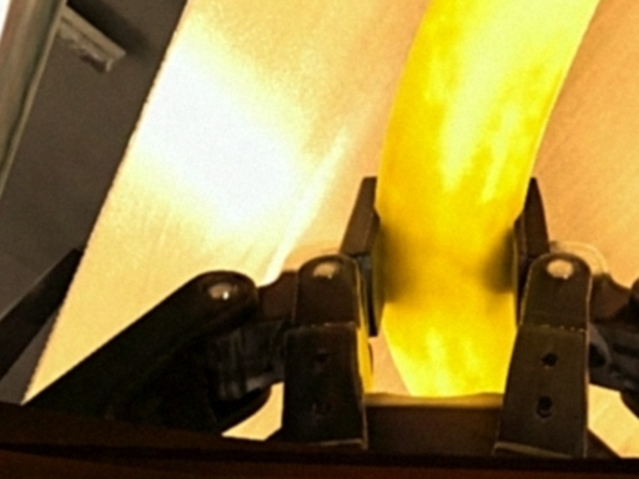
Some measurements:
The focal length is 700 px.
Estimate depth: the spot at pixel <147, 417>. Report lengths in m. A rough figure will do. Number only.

0.12

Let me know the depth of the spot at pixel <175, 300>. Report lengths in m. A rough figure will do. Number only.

0.14

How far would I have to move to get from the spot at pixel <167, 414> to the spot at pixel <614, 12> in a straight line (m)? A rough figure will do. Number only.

0.14

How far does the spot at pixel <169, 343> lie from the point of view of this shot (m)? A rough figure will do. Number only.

0.13

